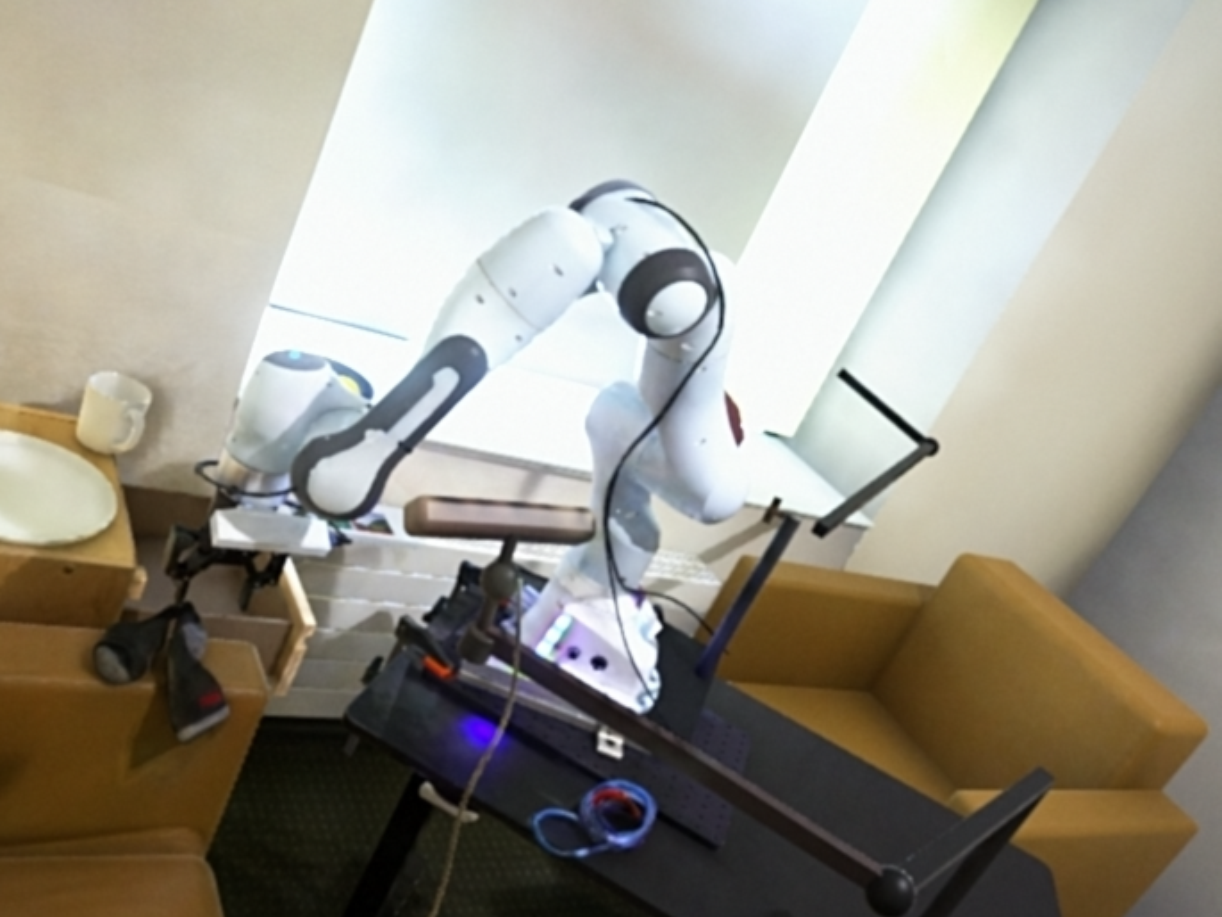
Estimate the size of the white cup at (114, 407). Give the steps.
Actual span ≈ 12.4 cm
Opposite edges: (103, 453), (123, 376)
Span in the image = √((123 - 103)² + (453 - 376)²) = 80 px
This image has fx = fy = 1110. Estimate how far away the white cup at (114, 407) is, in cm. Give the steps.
Depth = focal length · actual span / span in the image = 1110 · 12.4 / 80 = 172.1 cm
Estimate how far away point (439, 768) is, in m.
1.354
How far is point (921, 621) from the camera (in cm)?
266.3
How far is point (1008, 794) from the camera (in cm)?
108.1
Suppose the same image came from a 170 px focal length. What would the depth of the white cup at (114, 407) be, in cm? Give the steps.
Depth = focal length · actual span / span in the image = 170 · 12.4 / 80 = 26.4 cm
